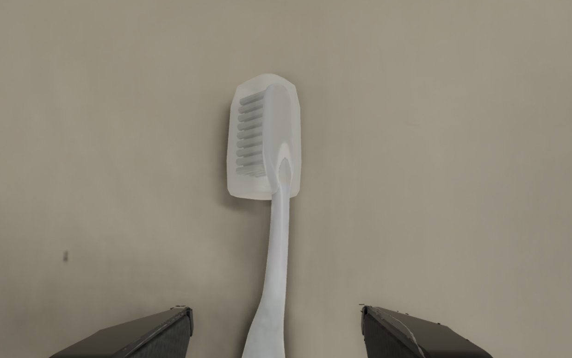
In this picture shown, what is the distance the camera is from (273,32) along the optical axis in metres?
0.122

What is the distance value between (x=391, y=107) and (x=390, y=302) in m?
0.061

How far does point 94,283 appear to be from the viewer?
105 millimetres

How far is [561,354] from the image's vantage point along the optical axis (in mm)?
105

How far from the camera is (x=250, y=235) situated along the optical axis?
10.9 centimetres

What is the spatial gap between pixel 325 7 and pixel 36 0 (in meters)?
0.097

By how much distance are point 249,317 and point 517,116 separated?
0.107m

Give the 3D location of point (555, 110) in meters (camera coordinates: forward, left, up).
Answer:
(0.119, -0.089, 0.023)

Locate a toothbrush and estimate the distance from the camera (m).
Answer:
[264, 351], 0.088 m

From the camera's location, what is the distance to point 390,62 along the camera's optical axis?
121 millimetres

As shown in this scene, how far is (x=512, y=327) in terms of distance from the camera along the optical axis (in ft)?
0.347

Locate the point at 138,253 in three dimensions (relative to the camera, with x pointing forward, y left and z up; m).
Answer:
(0.107, 0.044, -0.022)

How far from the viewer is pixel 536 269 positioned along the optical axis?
10.9 centimetres

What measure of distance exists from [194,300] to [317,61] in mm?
85

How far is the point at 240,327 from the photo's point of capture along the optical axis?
0.104 meters
